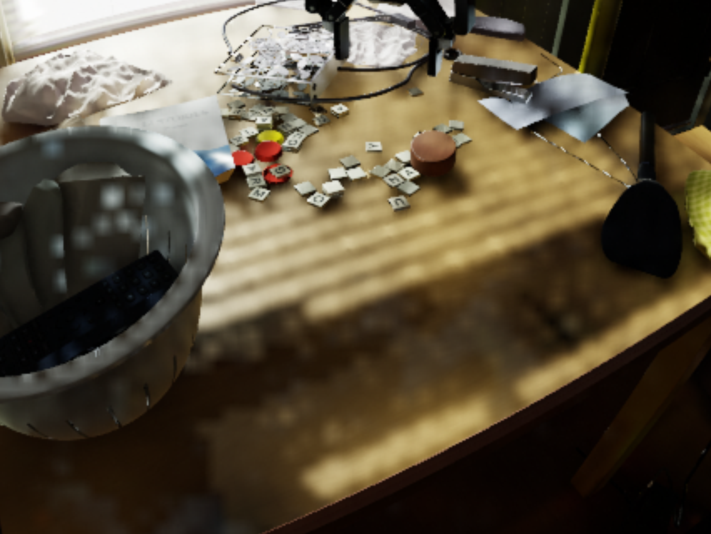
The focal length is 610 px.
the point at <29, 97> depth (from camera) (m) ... 0.737
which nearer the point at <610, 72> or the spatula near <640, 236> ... spatula near <640, 236>
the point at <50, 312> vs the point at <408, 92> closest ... point at <50, 312>
